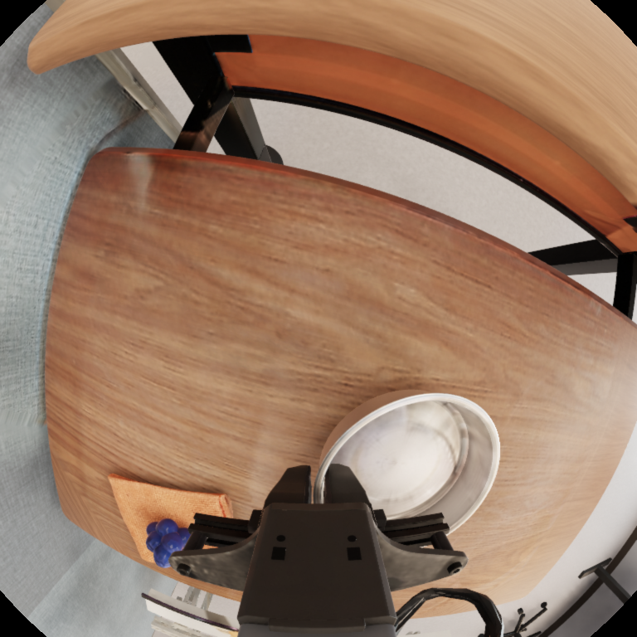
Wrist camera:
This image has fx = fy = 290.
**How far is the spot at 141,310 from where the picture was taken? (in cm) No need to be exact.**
17 centimetres.

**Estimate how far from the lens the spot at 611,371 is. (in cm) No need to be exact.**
17 centimetres.

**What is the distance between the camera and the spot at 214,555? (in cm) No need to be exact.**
6 centimetres.

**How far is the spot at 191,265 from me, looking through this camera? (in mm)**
166 millimetres.

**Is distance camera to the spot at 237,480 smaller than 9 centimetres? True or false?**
False.

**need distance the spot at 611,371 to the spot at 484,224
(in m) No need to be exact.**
0.74 metres.

